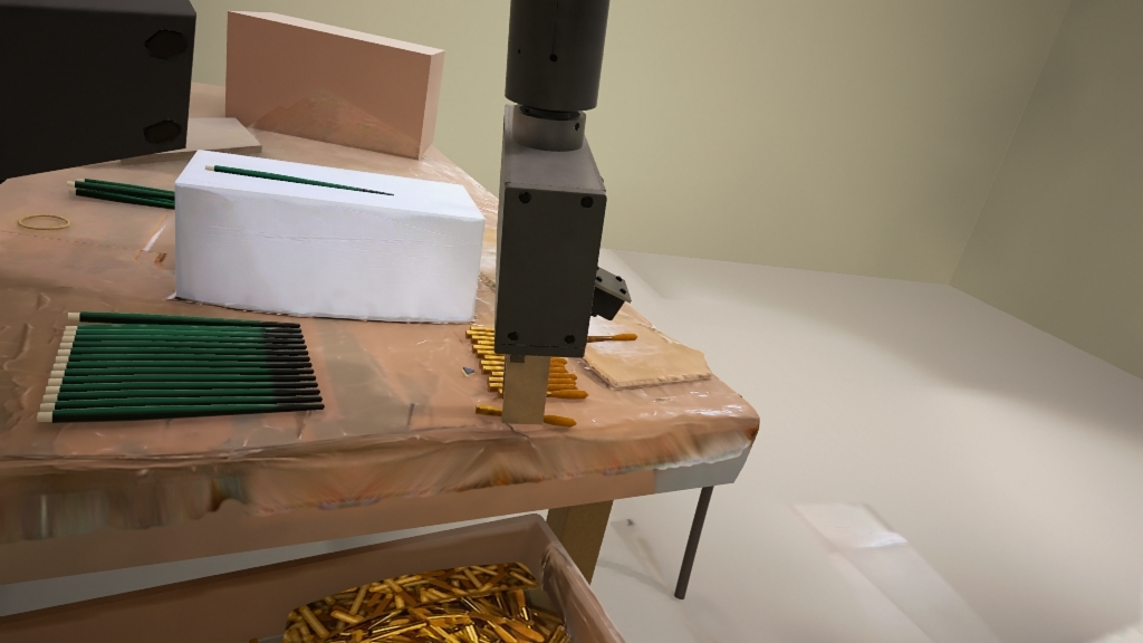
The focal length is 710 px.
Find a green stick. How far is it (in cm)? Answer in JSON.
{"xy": [126, 190], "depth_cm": 66.5}
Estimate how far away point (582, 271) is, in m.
0.318
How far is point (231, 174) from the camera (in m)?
0.522
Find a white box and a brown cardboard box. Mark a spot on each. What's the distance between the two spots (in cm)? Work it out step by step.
White box: pixel (303, 272), depth: about 51.8 cm
Brown cardboard box: pixel (346, 105), depth: about 108.0 cm
Difference in the image plane: about 32.9 cm
Depth difference = 108.0 - 51.8 = 56.2 cm
Straight-line distance = sqrt(difference in the image plane^2 + depth difference^2) = sqrt(32.9^2 + 56.2^2) = 65.1 cm
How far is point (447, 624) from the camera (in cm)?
47.9
